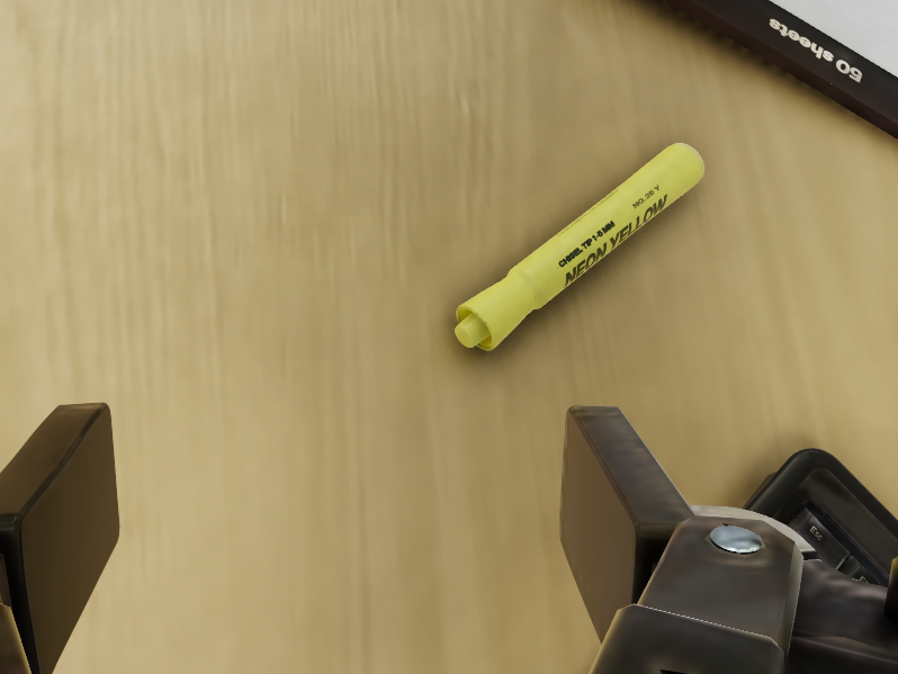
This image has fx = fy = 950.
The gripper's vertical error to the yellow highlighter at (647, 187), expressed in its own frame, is 1 cm up.
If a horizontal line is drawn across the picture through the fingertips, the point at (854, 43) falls above it.
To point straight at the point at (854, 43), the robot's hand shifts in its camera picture up.
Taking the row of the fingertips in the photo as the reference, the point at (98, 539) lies below it.
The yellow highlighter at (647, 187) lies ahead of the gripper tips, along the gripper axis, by 22 cm.
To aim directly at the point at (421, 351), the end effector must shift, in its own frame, down.
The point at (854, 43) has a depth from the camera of 40 cm.
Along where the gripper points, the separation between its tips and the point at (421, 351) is 18 cm.
